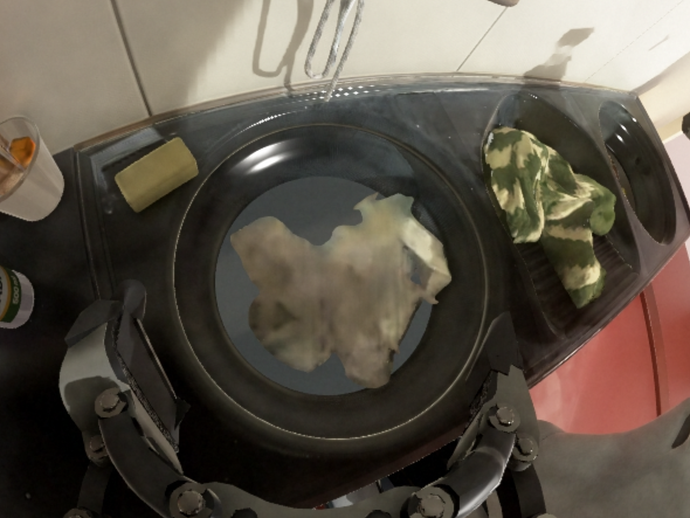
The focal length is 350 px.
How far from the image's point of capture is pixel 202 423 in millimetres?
321

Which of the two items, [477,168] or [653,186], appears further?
[653,186]

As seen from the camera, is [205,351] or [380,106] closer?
[205,351]

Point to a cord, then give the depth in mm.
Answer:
(352,39), 306 mm

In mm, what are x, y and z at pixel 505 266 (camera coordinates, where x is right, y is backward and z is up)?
(237, -477, -7)

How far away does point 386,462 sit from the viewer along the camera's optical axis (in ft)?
1.196

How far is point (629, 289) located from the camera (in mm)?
577

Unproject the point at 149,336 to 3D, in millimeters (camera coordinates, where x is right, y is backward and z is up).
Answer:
(-210, -327, -82)

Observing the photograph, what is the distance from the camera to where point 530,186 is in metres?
0.508

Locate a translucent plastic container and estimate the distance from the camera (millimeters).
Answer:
(38, 181), 244 millimeters

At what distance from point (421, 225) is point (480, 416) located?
0.495 metres

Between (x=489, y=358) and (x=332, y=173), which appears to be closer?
(x=489, y=358)

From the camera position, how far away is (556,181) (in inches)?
25.49

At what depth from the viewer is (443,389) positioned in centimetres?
46.0

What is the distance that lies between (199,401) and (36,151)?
1.018ft

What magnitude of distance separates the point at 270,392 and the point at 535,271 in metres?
0.489

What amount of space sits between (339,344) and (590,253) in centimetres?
41.7

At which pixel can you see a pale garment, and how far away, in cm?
[371,294], 50.9 cm

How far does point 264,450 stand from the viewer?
1.088 feet

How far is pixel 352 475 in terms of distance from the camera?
35.0 centimetres
